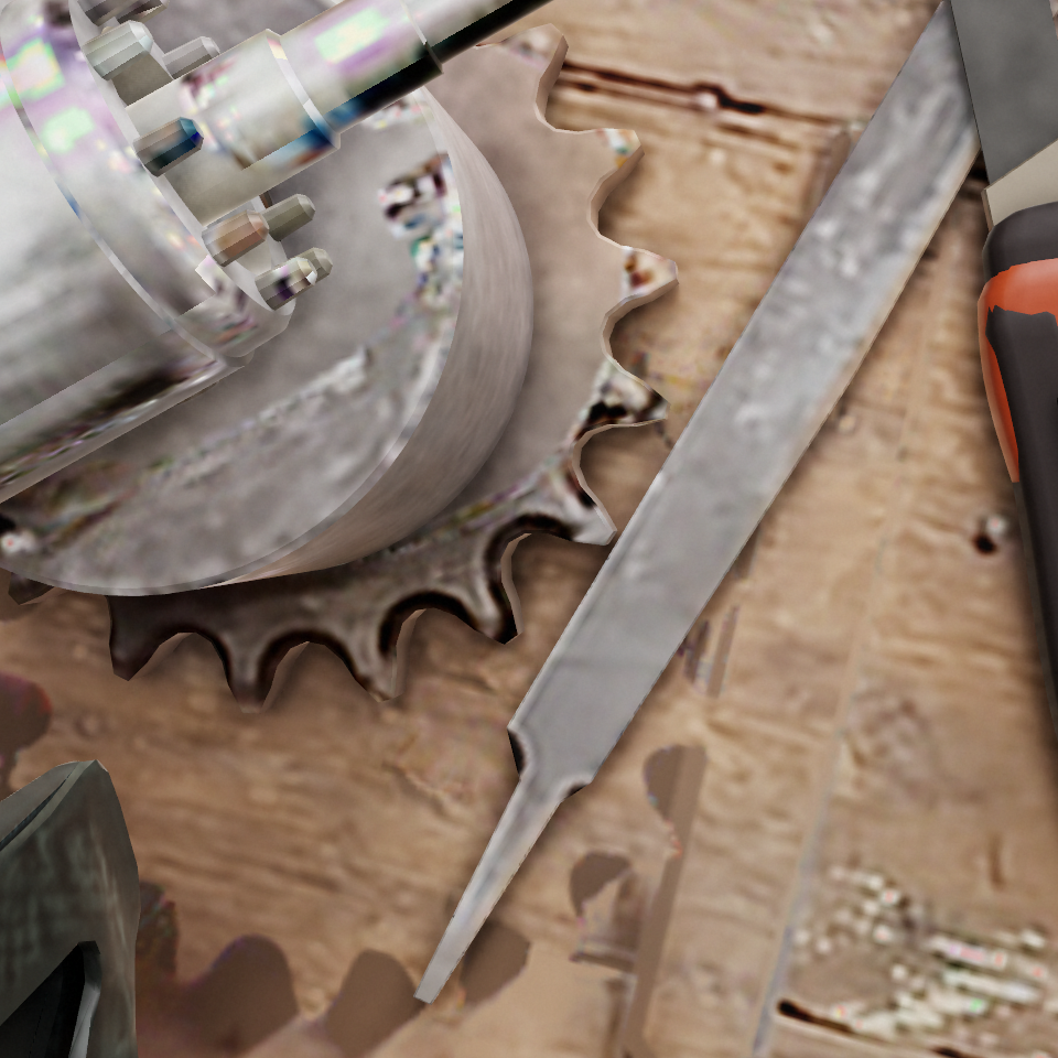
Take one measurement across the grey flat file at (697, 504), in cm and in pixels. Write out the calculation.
Physical size ~ 2.1 cm
Endpoints: (654, 478), (750, 536)
Size in pixels = sqrt((750 - 654)**2 + (536 - 478)**2) = 112 px
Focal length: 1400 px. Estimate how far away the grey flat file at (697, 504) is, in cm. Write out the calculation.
Distance = focal length * physical size / size in pixels = 1400 * 2.1 / 112 = 26.2 cm
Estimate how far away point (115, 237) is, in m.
0.159
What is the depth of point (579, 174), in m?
0.266
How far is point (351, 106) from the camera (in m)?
0.177
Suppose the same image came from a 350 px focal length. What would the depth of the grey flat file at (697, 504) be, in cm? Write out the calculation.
Distance = focal length * physical size / size in pixels = 350 * 2.1 / 112 = 6.6 cm
